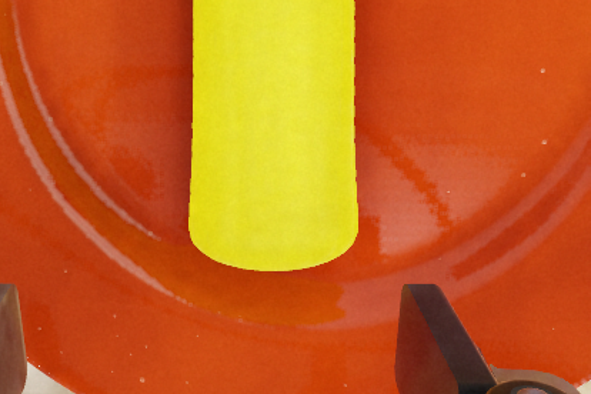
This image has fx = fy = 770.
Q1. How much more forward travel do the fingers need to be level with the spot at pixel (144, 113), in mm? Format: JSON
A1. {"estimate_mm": 84}

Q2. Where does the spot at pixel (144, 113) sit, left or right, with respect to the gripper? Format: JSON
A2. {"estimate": "left"}

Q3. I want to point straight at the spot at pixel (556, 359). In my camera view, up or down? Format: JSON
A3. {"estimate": "down"}

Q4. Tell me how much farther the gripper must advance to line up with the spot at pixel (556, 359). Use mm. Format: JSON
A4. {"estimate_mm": 48}

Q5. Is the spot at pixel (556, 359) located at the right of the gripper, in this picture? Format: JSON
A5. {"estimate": true}

